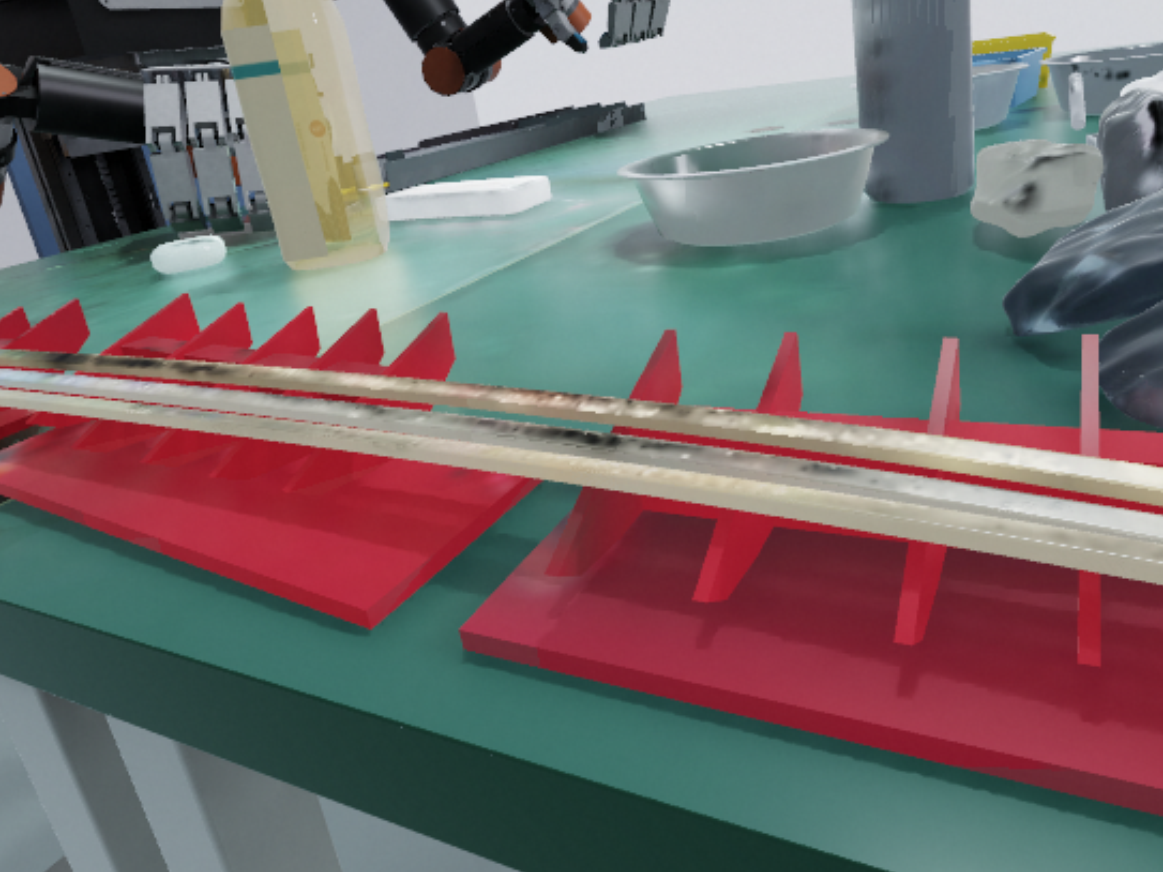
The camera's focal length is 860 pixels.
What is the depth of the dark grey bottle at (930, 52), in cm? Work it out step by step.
Physical size ≈ 6.8 cm
Opposite edges: (854, 54), (972, 51)
Size in the image = √((972 - 854)² + (54 - 51)²) = 118 px
Distance = focal length × physical size / size in the image = 860 × 6.8 / 118 = 49.6 cm
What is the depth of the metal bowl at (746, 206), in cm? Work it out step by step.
Physical size ≈ 12.8 cm
Opposite edges: (644, 205), (866, 174)
Size in the image = √((866 - 644)² + (205 - 174)²) = 224 px
Distance = focal length × physical size / size in the image = 860 × 12.8 / 224 = 49.1 cm
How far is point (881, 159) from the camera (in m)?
0.536
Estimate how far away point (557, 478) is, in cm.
19.1
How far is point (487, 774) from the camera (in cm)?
15.6
